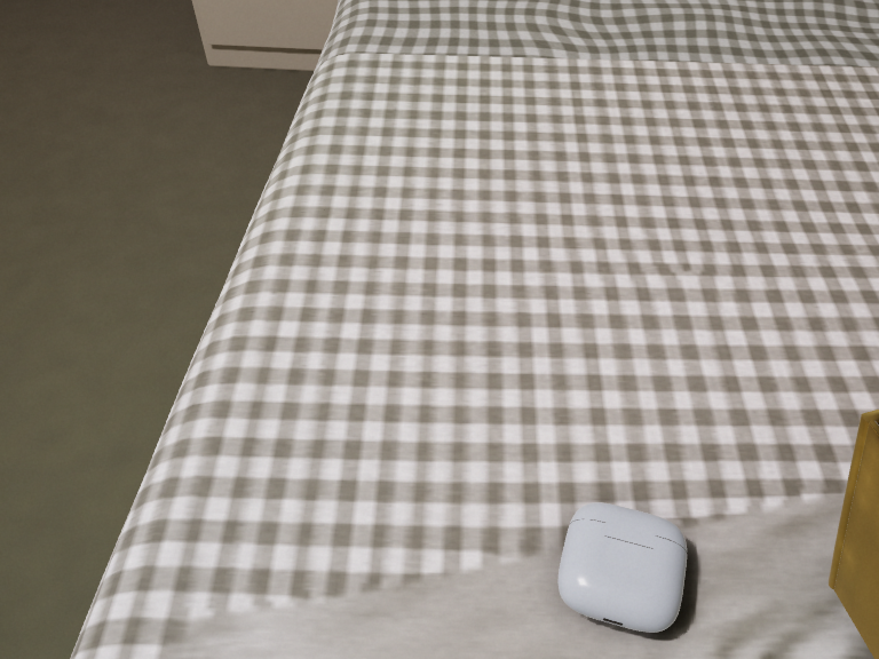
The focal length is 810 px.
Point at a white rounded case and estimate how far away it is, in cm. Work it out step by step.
Pixel: (633, 546)
Edges: (563, 552), (684, 582)
Span in the image = √((684 − 563)² + (582 − 552)²) = 125 px
Real span ≈ 4.9 cm
Depth = focal length × real span ÷ span in the image = 810 × 4.9 ÷ 125 = 31.8 cm
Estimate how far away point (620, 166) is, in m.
0.539
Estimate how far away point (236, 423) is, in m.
0.404
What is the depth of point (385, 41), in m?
0.641
